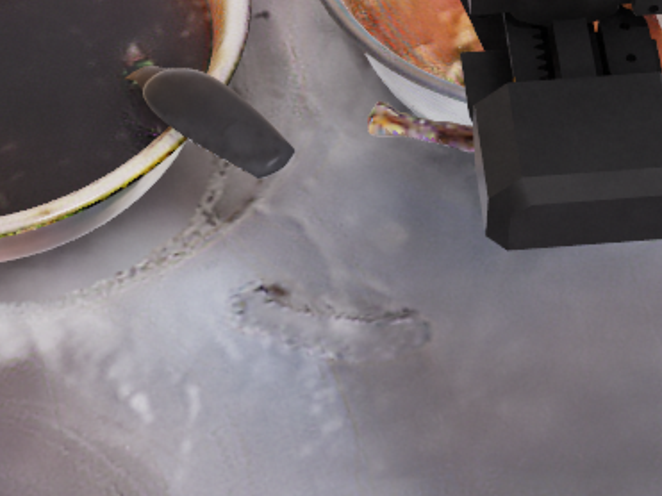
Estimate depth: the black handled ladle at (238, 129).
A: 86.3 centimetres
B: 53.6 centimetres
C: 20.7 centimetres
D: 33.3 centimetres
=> A
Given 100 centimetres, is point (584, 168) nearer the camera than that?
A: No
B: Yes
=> B
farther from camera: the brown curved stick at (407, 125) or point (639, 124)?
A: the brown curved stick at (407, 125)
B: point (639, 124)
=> A
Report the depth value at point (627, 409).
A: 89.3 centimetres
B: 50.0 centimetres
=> A
